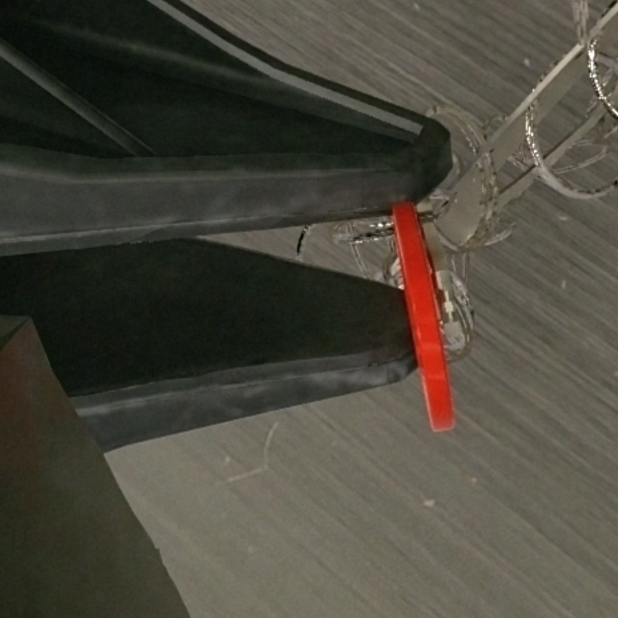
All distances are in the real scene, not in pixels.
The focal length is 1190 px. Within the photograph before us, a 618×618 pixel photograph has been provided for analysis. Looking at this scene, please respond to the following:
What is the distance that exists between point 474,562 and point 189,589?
0.189 meters

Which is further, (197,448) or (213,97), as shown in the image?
(197,448)

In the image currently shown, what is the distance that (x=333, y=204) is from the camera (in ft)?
0.444

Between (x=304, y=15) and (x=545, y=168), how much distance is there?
0.274 meters

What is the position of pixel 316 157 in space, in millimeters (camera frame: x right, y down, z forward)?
(1, -17, 135)

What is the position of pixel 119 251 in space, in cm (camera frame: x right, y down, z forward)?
(-2.8, -0.9, 17.8)

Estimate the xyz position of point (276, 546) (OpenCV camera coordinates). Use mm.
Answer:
(-16, 113, 567)

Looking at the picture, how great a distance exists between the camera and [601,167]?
0.393 m

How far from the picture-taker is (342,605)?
21.85 inches

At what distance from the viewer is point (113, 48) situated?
0.163 m

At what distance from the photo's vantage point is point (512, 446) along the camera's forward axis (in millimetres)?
460

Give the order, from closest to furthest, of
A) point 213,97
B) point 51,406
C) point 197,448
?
point 51,406 < point 213,97 < point 197,448

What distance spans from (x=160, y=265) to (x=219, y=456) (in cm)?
40.2

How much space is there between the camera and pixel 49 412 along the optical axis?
3.1 centimetres

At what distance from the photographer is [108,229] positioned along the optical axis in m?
0.133

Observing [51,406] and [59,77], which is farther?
[59,77]

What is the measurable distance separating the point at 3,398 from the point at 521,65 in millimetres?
386

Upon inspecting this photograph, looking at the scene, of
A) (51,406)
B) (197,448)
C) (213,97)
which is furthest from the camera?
(197,448)

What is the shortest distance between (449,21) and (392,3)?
2.3 centimetres

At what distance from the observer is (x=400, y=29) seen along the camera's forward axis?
1.371 feet

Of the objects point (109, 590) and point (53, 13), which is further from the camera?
point (53, 13)

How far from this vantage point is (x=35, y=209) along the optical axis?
0.426 feet

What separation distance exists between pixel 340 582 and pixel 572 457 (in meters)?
0.152
